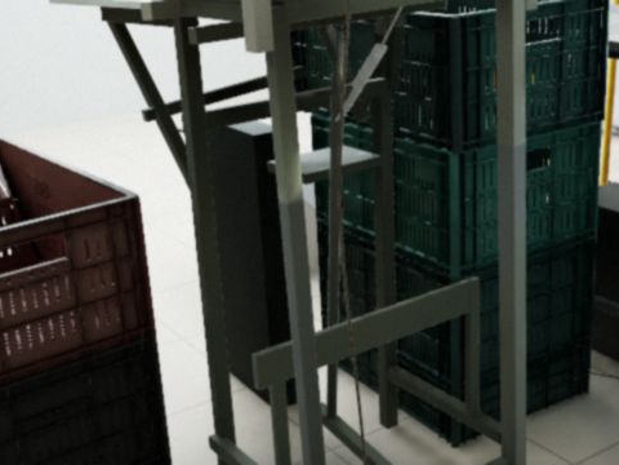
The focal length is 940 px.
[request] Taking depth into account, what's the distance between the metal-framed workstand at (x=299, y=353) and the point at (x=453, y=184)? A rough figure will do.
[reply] approximately 2 ft
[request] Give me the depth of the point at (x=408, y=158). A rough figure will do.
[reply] approximately 6 ft
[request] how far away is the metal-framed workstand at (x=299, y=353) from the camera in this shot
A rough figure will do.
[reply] approximately 4 ft
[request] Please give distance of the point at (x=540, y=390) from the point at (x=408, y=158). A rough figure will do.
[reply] approximately 2 ft
